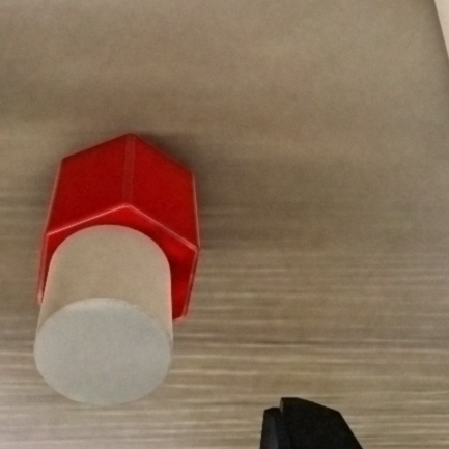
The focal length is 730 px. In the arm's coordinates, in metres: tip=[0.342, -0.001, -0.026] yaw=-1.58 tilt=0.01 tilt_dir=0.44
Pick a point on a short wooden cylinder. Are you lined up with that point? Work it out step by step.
Short wooden cylinder: pixel (101, 308)
Spot straight below the gripper: (123, 352)
Error right in the image ~ -0.005 m
Error up in the image ~ 0.011 m
Image right, in the arm's axes = (cos(yaw), sin(yaw)) = (cos(-1.58), sin(-1.58)) = (-0.009, -1.000)
Image up, in the arm's axes = (-sin(yaw), cos(yaw)) = (1.000, -0.009)
Move = error right * image right + error up * image up = -0.005 * (-0.009, -1.000) + 0.011 * (1.000, -0.009) = (0.011, 0.005) m
Goal = tip + move = (0.342, -0.001) + (0.011, 0.005) = (0.353, 0.004) m
Distance to move = sqrt(0.011**2 + 0.005**2) = 0.012 m
Lined up (within 0.02 m)? 0.012 < 0.02, so yes
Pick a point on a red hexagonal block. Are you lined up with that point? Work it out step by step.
Red hexagonal block: pixel (118, 167)
Spot straight below the gripper: (123, 352)
Error right in the image ~ -0.002 m
Error up in the image ~ 0.018 m
Image right, in the arm's axes = (cos(yaw), sin(yaw)) = (cos(-1.58), sin(-1.58)) = (-0.009, -1.000)
Image up, in the arm's axes = (-sin(yaw), cos(yaw)) = (1.000, -0.009)
Move = error right * image right + error up * image up = -0.002 * (-0.009, -1.000) + 0.018 * (1.000, -0.009) = (0.018, 0.002) m
Goal = tip + move = (0.342, -0.001) + (0.018, 0.002) = (0.360, 0.001) m
Distance to move = sqrt(0.018**2 + 0.002**2) = 0.018 m
Lined up (within 0.02 m)? 0.018 < 0.02, so yes
